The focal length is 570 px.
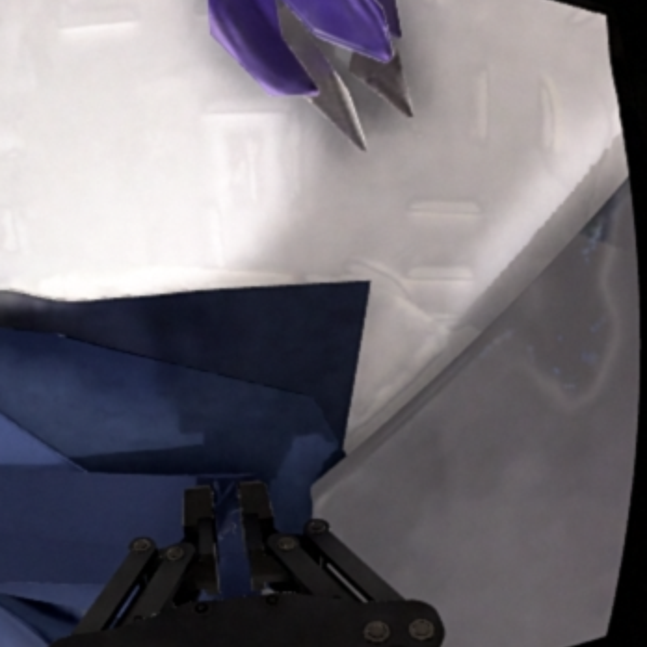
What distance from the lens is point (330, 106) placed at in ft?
0.42

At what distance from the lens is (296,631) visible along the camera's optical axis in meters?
0.11

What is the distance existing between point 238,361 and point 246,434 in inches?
1.08

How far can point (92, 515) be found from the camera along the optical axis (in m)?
0.18

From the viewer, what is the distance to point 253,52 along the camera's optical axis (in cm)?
11.7

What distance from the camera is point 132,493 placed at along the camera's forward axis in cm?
17.7

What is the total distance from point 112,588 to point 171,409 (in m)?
0.06

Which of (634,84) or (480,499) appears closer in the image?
(634,84)

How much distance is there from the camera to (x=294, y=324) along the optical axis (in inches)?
6.44

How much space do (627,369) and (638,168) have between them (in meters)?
0.12

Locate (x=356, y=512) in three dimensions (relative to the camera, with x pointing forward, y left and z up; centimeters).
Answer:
(17.3, -1.1, -5.9)

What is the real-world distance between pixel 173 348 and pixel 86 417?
4.2 cm

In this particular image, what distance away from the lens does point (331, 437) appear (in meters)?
0.18

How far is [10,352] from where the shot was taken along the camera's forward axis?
0.16 meters

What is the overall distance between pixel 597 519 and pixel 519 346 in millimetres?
51

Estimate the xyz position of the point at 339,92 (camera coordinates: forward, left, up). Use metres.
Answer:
(0.127, -0.005, 0.054)

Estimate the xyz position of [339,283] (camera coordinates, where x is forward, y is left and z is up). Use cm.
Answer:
(15.9, -0.4, 1.1)

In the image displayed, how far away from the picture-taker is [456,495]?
0.15 m
